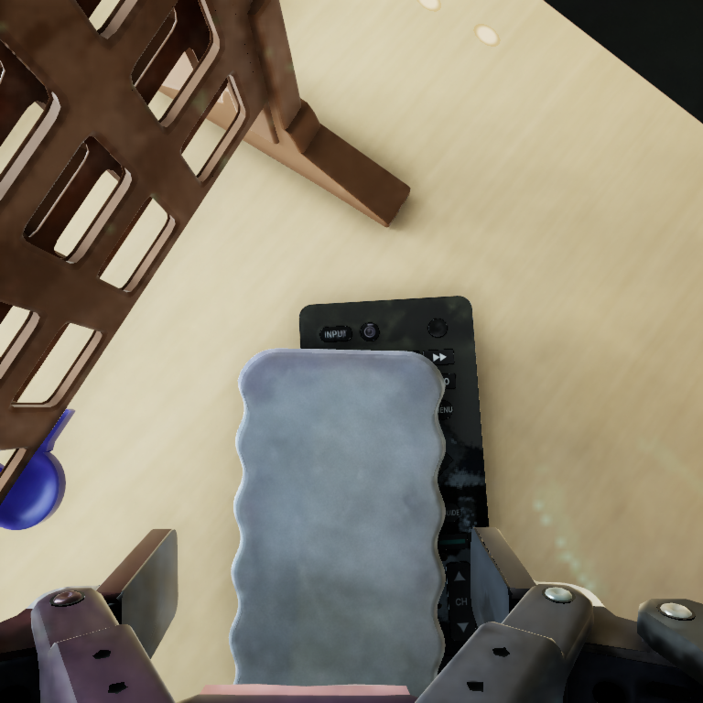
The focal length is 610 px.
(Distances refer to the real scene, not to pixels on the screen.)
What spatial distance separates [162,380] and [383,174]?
0.105 m

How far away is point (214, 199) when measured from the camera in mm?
219

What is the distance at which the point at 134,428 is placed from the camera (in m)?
0.212

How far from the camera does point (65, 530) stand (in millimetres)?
209

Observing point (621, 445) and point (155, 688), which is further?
point (621, 445)

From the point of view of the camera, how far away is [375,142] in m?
0.221

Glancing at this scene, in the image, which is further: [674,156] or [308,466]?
[674,156]

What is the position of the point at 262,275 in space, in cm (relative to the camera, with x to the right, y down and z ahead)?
(-3.2, -2.7, 21.7)

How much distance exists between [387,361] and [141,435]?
97 mm

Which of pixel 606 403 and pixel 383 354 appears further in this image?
pixel 606 403

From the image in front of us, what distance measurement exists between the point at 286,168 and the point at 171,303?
0.208 ft

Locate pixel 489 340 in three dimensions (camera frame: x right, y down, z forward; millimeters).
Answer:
(48, -4, 215)

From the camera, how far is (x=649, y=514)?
20.9 cm

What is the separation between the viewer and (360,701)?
0.282 ft

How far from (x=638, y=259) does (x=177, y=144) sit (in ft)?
0.534

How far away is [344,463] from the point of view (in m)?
0.166

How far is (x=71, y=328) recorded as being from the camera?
21.5 centimetres
